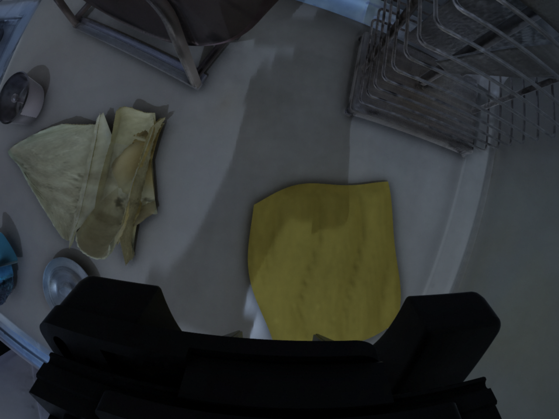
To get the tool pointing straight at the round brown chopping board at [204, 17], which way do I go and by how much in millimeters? 49 left; 180 up
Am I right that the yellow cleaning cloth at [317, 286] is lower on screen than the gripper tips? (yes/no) No.
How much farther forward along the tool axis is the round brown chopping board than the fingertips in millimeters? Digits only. 80
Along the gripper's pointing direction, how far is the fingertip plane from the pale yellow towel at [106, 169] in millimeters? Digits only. 126
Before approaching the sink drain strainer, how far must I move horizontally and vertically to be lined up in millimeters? 297 left; 151 up
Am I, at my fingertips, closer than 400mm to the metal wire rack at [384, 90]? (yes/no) Yes.
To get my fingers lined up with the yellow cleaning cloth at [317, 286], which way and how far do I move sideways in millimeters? 33 right
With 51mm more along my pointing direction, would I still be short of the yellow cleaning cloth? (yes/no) Yes.
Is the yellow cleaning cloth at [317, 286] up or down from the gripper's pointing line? down
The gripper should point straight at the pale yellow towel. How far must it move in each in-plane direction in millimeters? 172 left; 66 up
